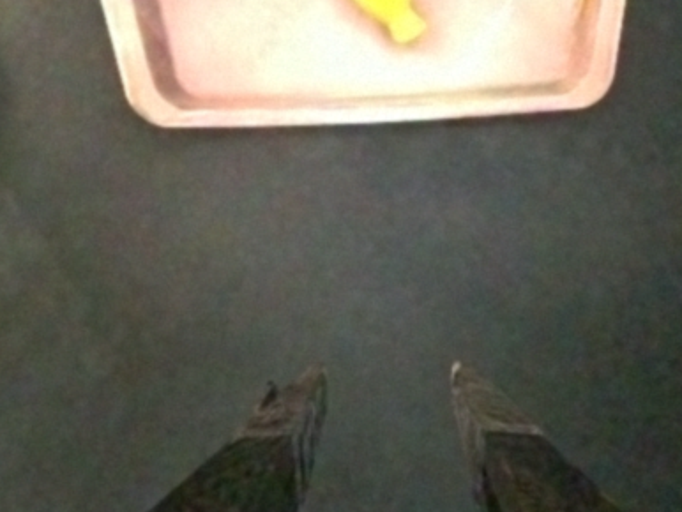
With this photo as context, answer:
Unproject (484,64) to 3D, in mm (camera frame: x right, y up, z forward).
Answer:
(69, 91, 190)

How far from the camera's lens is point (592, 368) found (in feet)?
0.843

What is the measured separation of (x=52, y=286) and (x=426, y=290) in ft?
0.588

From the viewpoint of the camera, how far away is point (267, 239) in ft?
0.741

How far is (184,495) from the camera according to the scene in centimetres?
9.0

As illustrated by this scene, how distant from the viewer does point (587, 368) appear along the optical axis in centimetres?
25.7

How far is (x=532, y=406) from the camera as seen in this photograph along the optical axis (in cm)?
26.6

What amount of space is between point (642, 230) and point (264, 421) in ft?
0.710

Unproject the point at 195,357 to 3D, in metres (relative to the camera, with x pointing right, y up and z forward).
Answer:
(-0.069, -0.044, 0.250)

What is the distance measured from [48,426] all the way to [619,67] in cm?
33.4

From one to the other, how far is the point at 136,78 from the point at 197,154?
0.041 meters

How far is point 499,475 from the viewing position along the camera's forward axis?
93 mm

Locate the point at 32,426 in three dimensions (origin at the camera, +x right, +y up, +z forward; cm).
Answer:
(-14.9, -7.6, 26.4)

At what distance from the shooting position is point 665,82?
19.4 cm

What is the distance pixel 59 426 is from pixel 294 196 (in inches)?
6.55

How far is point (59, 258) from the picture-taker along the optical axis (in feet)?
0.751

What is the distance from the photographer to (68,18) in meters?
0.186
